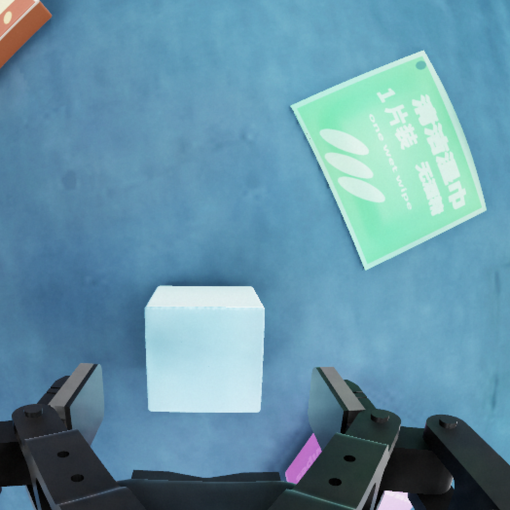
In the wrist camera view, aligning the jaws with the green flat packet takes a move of three inches to the right and four inches up.
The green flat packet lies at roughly eight inches from the camera.
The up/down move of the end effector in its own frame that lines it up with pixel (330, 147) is four inches up.
